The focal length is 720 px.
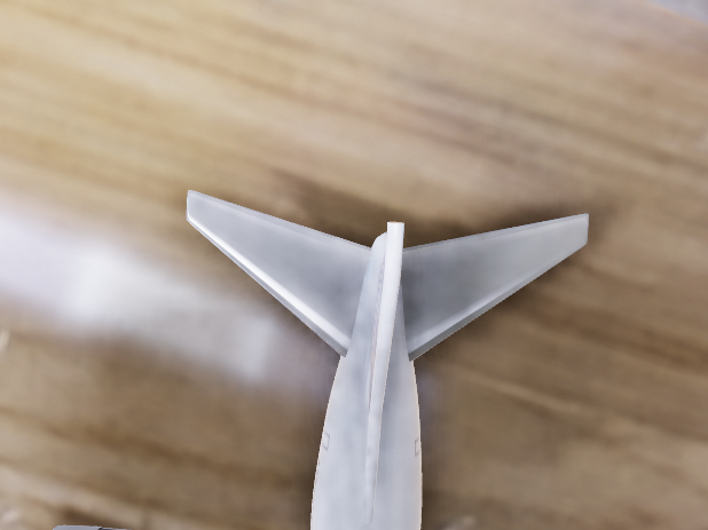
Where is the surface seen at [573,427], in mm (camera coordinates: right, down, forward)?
(37, 28, 121)

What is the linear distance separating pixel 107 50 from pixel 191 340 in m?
0.05

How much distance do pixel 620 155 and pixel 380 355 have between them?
0.06 m

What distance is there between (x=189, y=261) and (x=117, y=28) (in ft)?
0.13

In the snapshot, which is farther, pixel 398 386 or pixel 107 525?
pixel 107 525

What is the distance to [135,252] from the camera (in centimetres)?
11.9

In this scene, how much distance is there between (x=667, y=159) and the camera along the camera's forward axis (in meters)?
0.12

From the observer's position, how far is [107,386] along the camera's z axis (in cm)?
12.2

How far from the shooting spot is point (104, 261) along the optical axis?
0.12m

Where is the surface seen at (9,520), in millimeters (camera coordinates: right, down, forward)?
(-60, 45, 125)

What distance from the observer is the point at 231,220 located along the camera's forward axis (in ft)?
0.32

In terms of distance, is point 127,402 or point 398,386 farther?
point 127,402

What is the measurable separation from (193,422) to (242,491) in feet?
0.05

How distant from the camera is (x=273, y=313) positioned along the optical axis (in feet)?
0.39

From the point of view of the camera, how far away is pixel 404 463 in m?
0.10

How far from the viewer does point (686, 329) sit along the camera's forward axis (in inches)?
4.69

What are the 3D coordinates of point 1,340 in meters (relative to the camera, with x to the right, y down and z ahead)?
(-0.060, 0.013, 0.121)

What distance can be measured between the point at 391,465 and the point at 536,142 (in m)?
0.06

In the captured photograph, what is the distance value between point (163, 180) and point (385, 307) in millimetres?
59

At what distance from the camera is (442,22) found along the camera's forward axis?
114 millimetres
